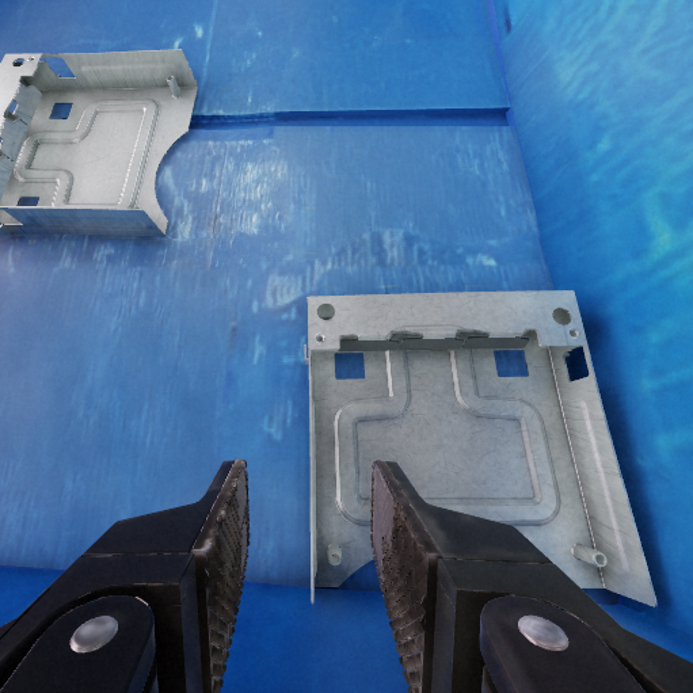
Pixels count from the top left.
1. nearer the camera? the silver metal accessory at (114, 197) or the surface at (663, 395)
surface at (663, 395)
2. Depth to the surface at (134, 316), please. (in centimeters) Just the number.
16.5
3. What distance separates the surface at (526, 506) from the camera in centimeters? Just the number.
15.2
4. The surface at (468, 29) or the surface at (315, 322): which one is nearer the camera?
surface at (315, 322)
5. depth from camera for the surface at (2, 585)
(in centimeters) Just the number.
11.4
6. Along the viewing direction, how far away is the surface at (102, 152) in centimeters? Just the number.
19.5
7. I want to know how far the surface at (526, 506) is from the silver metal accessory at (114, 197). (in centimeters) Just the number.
26.0
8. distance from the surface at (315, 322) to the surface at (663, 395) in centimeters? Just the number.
12.8
